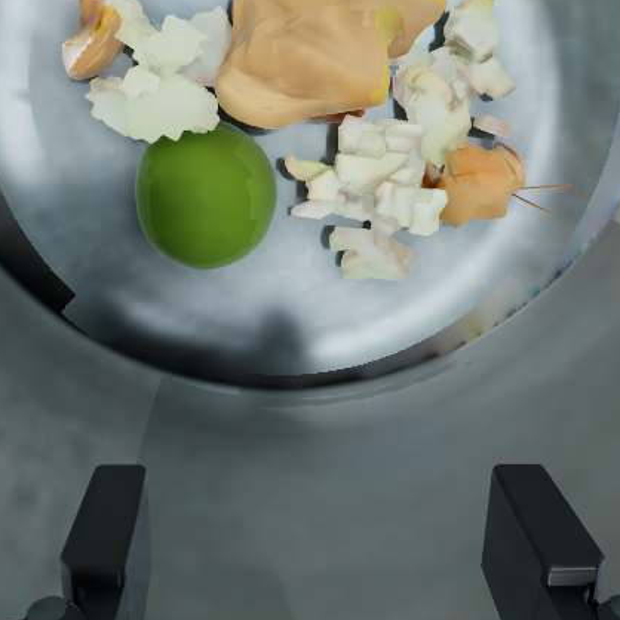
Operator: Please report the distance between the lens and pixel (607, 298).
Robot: 0.228 m
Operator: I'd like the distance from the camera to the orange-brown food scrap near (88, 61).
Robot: 0.209 m
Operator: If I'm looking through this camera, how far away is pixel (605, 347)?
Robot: 0.216 m
